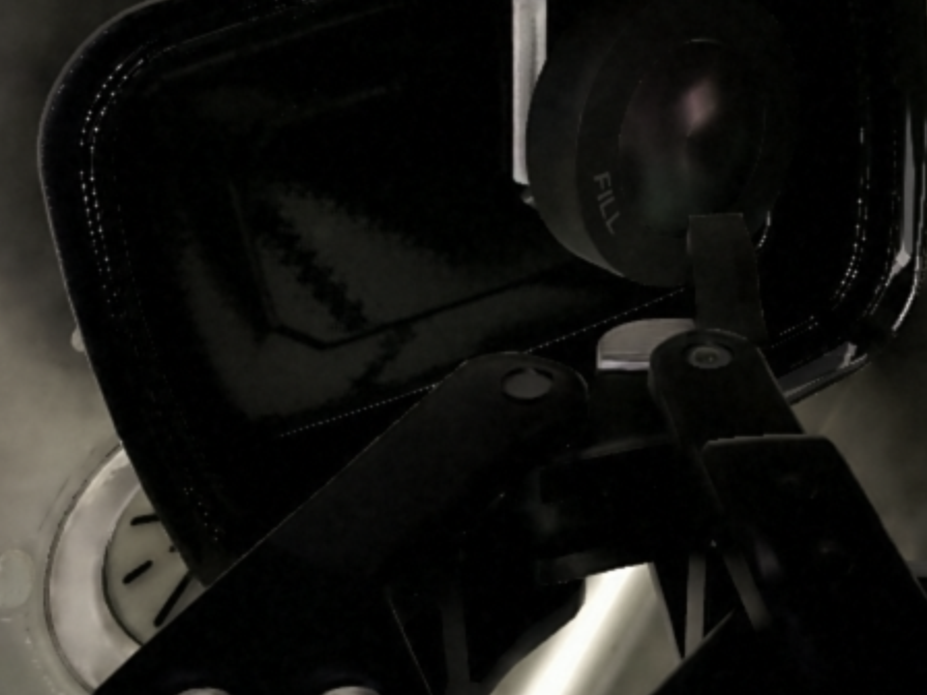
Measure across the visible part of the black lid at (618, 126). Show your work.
Real span ~ 8.1 cm
Endpoints: (513, 126), (796, 126)
Span in the image = 796 - 513 = 283 px
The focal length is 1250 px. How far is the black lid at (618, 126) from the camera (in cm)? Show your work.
Distance from the camera = focal length * real span / span in the image = 1250 * 8.1 / 283 = 35.8 cm
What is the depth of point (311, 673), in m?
0.087
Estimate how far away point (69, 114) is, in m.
0.240
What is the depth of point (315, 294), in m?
0.327
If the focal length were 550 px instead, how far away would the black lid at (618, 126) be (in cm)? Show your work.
Distance from the camera = focal length * real span / span in the image = 550 * 8.1 / 283 = 15.7 cm
